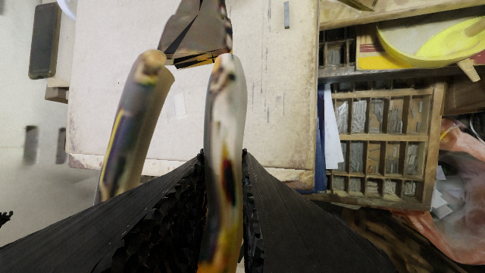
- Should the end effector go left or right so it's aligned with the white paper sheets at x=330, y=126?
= right
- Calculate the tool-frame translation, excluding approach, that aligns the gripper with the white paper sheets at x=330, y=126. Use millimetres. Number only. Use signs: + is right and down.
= (220, 137)
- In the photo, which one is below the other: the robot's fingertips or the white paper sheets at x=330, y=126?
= the robot's fingertips
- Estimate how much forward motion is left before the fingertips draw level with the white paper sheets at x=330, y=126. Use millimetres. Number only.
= 316
